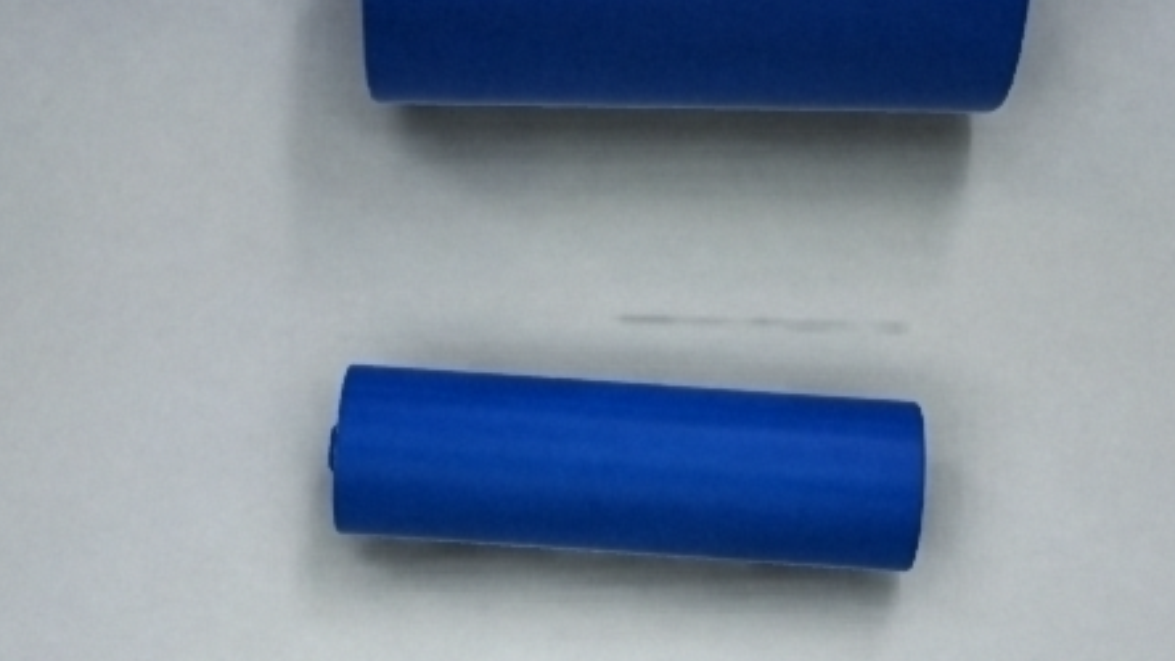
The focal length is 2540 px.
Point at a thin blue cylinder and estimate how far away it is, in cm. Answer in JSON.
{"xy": [387, 440], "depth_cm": 21.2}
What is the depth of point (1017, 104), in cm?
24.4
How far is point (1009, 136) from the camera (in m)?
0.243
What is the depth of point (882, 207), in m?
0.239
